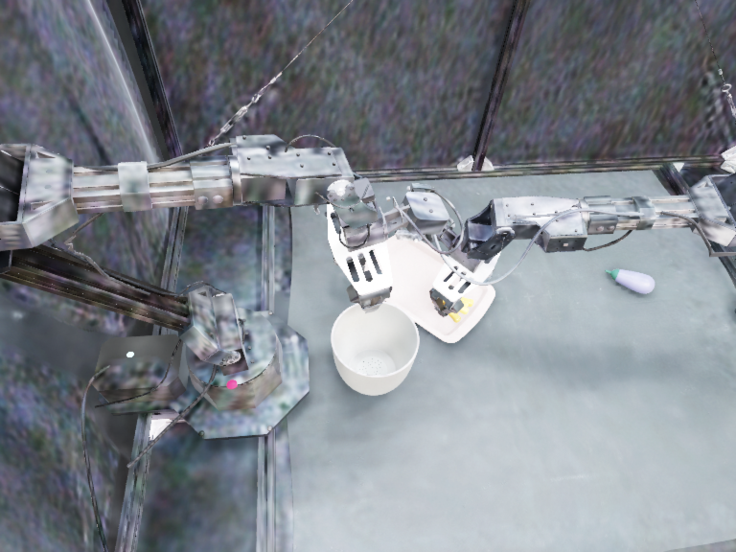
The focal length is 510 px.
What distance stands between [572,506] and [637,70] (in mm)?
772

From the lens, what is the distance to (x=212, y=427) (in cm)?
70.4

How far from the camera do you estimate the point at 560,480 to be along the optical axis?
0.708 m

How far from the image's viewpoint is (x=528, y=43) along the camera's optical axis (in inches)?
34.83

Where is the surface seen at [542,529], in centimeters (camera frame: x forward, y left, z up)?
(67.0, -23.1, -33.5)

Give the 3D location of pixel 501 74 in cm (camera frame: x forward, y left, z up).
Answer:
(87.9, -23.2, 35.1)

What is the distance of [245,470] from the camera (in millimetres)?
700

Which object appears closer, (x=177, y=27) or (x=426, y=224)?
(x=426, y=224)

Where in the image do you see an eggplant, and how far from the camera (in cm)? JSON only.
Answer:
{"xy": [647, 282], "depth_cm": 88.3}

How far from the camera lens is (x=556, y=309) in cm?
88.1

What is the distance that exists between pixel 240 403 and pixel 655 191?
37.03 inches

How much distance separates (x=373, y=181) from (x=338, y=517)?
2.105ft

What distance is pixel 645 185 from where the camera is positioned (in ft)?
3.549

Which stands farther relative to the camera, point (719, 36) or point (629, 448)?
point (719, 36)

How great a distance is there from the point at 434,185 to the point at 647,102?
44.2cm

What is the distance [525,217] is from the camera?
650 mm

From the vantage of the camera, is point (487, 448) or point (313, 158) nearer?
point (313, 158)

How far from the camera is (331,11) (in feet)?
2.623
